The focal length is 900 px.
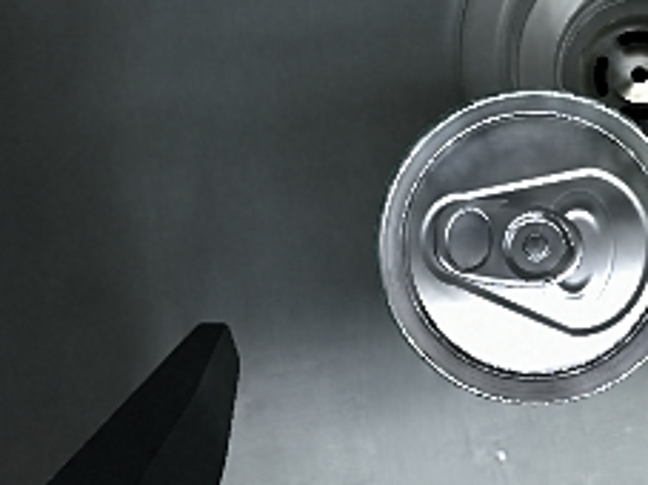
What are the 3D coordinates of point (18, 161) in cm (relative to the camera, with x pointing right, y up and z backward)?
(-7.1, 2.0, -23.8)

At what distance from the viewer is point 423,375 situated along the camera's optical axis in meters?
0.256

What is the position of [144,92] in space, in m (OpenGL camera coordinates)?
(-0.047, 0.041, -0.262)

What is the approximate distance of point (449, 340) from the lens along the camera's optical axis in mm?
154

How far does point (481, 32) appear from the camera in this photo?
252mm

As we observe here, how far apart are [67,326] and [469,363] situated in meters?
0.126

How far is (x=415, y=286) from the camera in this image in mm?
155

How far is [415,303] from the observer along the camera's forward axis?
6.17 inches

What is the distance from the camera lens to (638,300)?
147 millimetres

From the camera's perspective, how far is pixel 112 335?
0.256 m

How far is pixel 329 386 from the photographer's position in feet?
0.856

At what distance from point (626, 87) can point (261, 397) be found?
0.153 metres
